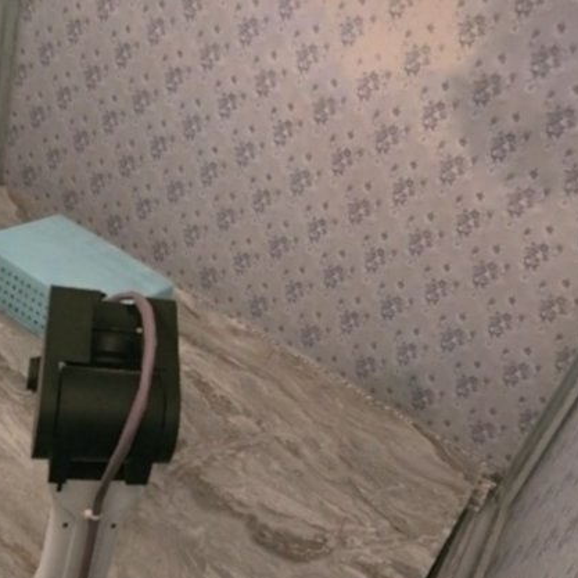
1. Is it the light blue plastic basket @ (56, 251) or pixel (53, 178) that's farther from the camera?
Pixel (53, 178)
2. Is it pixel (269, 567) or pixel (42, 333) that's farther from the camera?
Pixel (42, 333)
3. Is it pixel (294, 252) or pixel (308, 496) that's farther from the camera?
Pixel (294, 252)
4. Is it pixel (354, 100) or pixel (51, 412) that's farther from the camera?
Pixel (354, 100)
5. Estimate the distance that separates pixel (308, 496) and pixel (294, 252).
452 mm
